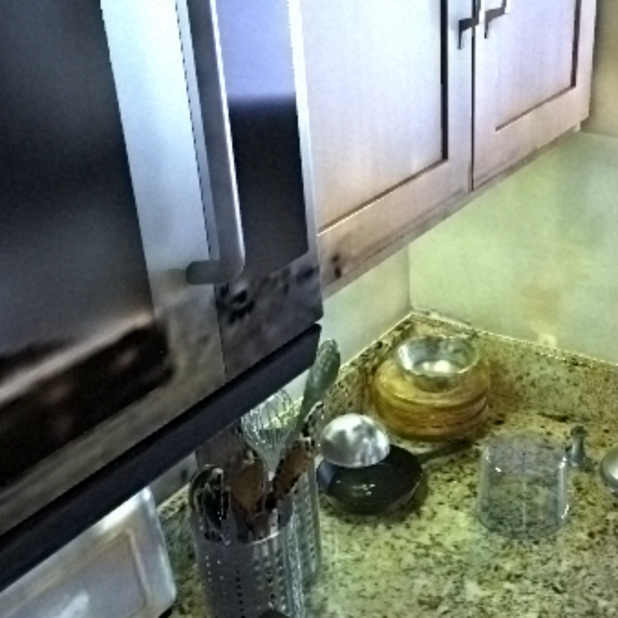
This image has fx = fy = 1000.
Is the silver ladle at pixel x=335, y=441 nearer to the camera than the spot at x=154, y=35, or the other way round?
The spot at x=154, y=35
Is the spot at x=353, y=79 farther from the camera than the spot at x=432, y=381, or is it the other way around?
The spot at x=432, y=381
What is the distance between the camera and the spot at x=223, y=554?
113.0 cm
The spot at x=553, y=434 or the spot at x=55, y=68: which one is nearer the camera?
The spot at x=55, y=68
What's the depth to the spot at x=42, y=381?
59.5 cm
